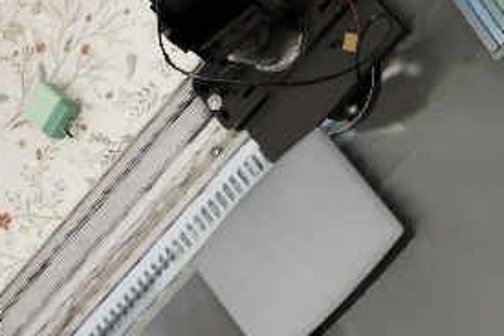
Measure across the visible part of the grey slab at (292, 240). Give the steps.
True size ≈ 14.0 cm
Edges: (245, 192), (347, 295)
Size in pixels = √((347 - 245)² + (295 - 192)²) = 145 px
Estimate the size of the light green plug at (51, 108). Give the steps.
True size ≈ 5.2 cm
Edges: (34, 91), (70, 128)
Size in pixels = √((70 - 34)² + (128 - 91)²) = 52 px
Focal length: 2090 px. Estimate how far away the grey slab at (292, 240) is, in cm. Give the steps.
Distance = focal length · true size / size in pixels = 2090 · 14.0 / 145 = 201.8 cm
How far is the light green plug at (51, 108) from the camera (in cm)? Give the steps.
Distance = focal length · true size / size in pixels = 2090 · 5.2 / 52 = 209.0 cm
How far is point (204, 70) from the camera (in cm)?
201.1
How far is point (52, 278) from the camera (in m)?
2.106
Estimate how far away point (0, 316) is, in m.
2.148
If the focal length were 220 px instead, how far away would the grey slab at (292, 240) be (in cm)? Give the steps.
Distance = focal length · true size / size in pixels = 220 · 14.0 / 145 = 21.2 cm
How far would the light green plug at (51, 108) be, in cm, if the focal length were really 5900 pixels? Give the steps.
Distance = focal length · true size / size in pixels = 5900 · 5.2 / 52 = 590.0 cm
